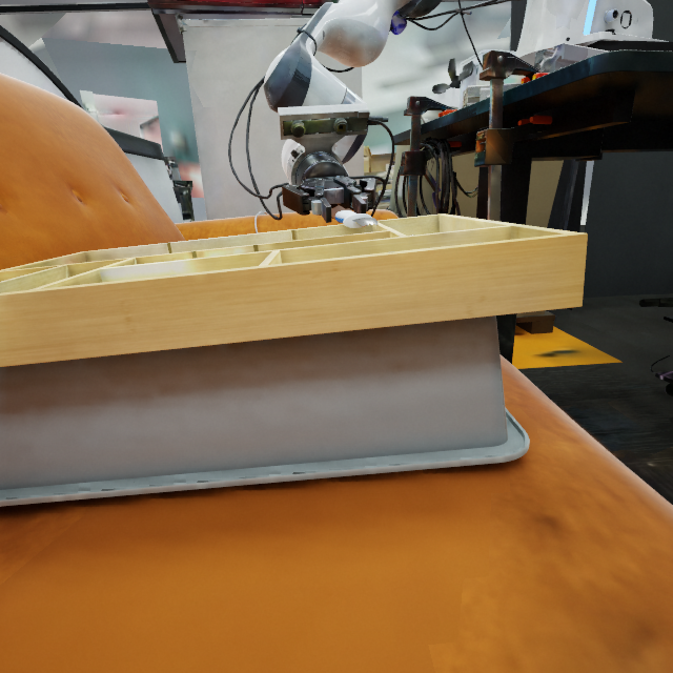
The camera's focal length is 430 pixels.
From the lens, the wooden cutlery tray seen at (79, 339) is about 24.8 centimetres away.
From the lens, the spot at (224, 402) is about 29.0 centimetres away.
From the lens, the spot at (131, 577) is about 23.3 centimetres away.
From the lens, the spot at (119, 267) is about 31.8 centimetres away.
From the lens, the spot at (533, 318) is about 188.5 centimetres away.
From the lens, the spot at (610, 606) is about 19.7 centimetres away.
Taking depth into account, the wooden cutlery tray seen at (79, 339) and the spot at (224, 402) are 9.4 centimetres apart.
